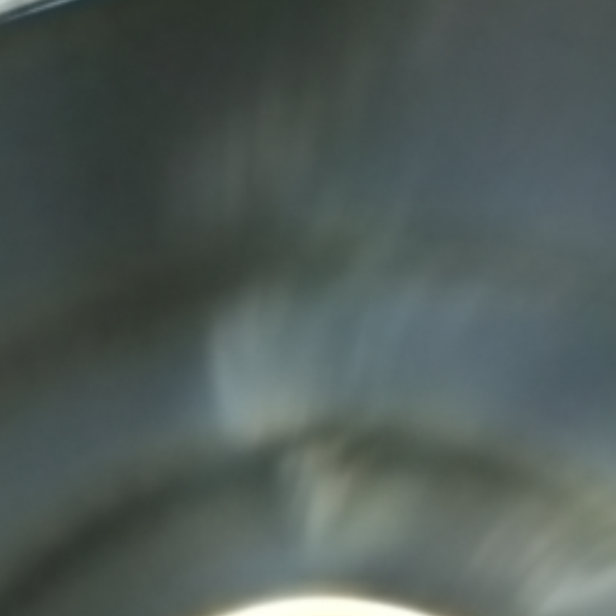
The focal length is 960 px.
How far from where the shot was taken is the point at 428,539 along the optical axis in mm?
169

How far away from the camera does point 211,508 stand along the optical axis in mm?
155

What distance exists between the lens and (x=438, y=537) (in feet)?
0.552

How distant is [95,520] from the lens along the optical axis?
0.137 metres

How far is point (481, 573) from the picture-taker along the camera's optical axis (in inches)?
6.73

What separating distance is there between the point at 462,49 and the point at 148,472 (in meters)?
0.072

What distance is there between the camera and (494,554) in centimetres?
16.8

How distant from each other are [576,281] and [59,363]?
0.214 ft

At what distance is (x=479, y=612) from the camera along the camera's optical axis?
173mm

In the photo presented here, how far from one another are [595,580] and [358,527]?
0.039m

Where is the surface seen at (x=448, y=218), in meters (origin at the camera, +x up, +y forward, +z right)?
(0.011, 0.114, 0.016)

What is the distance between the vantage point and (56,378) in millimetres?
112

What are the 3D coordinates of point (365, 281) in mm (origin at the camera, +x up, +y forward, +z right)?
(3, 124, 7)

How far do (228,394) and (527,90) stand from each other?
5.6 cm

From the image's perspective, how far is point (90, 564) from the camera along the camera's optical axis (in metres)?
0.147

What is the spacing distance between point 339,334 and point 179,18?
0.058 metres

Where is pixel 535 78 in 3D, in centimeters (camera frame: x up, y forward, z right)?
(2.4, 10.0, 2.3)

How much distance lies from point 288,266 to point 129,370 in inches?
0.95
